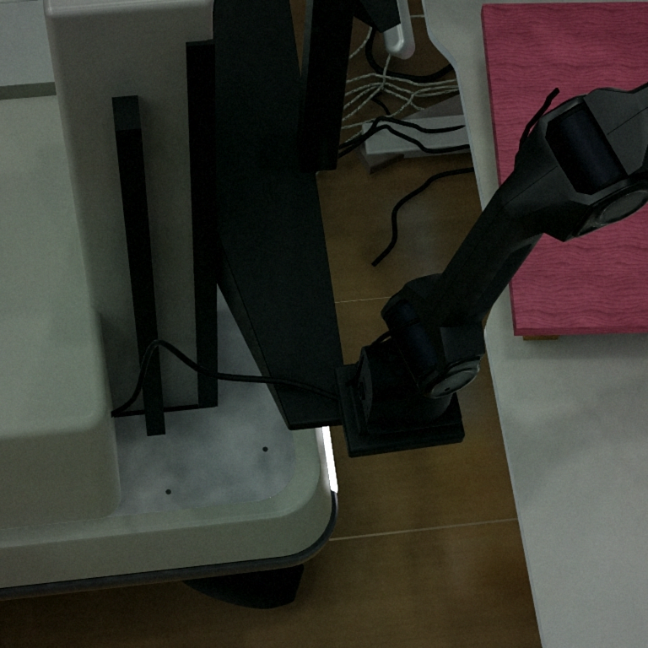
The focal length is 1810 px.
estimated depth of pixel 180,257 (m) ... 1.98
farthest of pixel 483,634 and pixel 115,183 ... pixel 483,634
pixel 506,475 / pixel 115,183 distance (m) ... 1.14
estimated 3D distance, pixel 117,227 to pixel 422,394 (m) ... 0.41
